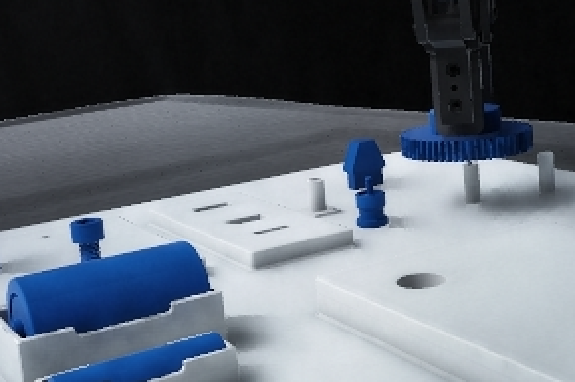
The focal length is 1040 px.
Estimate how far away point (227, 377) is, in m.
0.30
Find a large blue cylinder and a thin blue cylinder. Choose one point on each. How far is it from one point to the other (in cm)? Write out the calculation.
Large blue cylinder: at (108, 282), depth ≈ 32.3 cm
Thin blue cylinder: at (167, 359), depth ≈ 29.7 cm
Offset across the image ≈ 2.9 cm
Depth offset = 32.3 - 29.7 = 2.6 cm
Total distance = √(offset across the image² + depth offset²) = √(2.9² + 2.6²) = 3.9 cm
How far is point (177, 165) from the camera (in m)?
0.72
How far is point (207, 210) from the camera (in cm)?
50.5
